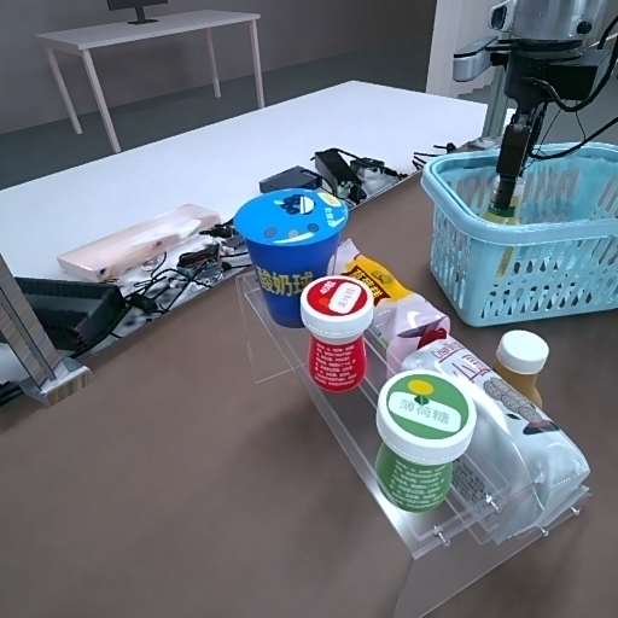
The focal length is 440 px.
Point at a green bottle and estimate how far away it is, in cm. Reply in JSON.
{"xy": [418, 408], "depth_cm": 24.7}
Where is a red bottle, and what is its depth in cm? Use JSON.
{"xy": [347, 309], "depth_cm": 31.5}
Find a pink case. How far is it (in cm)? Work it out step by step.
Pixel: (153, 231)
Edge pixels: (71, 272), (218, 212)
Size in pixels = √((218 − 71)² + (272 − 212)²) = 159 px
Actual size ≈ 30.5 cm
Distance from the camera = focal length × actual size / size in pixels = 440 × 30.5 / 159 = 84.4 cm
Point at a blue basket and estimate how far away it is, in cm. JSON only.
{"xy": [551, 234], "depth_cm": 50.0}
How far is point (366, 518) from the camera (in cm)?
43.7
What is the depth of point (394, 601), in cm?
38.1
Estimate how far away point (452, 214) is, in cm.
55.0
